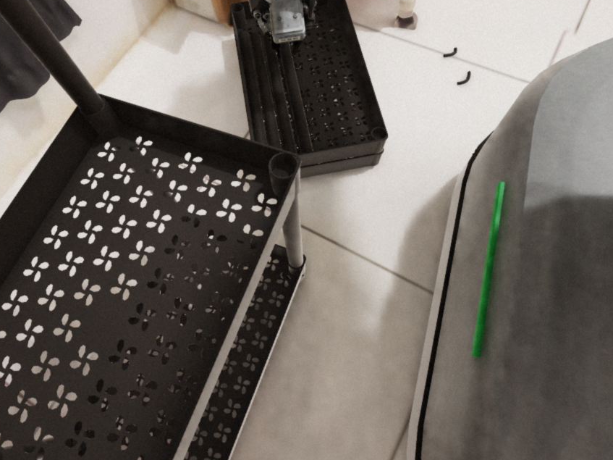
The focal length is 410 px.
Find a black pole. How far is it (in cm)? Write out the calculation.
Position in the image: (19, 15)
Edge pixels: (9, 25), (32, 6)
Span in the image = √((32 − 9)² + (25 − 6)²) = 30 px
True span ≈ 1.8 cm
Distance from the camera = focal length × true span / span in the image = 410 × 1.8 / 30 = 24.6 cm
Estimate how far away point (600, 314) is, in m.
0.28
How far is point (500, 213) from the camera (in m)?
0.37
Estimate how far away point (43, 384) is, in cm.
29.0
